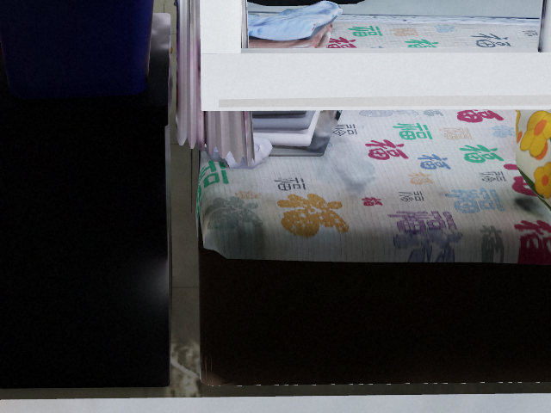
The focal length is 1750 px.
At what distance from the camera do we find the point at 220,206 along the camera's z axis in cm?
408.1

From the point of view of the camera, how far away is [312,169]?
13.959ft

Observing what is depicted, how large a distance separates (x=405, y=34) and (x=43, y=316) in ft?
4.777

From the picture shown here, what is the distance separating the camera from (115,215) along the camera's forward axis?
12.980 feet

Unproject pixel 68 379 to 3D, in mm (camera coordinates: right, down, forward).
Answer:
(-496, 415, 4179)

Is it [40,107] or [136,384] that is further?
[136,384]

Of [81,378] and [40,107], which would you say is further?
[81,378]

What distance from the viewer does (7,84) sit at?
153.68 inches

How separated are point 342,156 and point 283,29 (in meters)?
0.546

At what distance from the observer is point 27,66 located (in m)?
3.792

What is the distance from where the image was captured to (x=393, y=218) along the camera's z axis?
405.3 centimetres

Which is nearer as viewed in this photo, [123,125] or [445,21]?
[123,125]

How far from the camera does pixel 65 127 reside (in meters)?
3.832

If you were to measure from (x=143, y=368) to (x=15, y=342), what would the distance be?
1.019 ft

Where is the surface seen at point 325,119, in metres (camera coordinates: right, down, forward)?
(0.127, -0.223, 4.461)

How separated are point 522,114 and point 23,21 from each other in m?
1.259

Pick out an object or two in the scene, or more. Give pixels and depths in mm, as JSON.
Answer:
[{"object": "white dotted cloth", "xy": [508, 21], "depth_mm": 5038}, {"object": "light blue folded garment", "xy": [323, 12], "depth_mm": 4827}]

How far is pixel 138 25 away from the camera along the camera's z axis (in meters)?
3.759
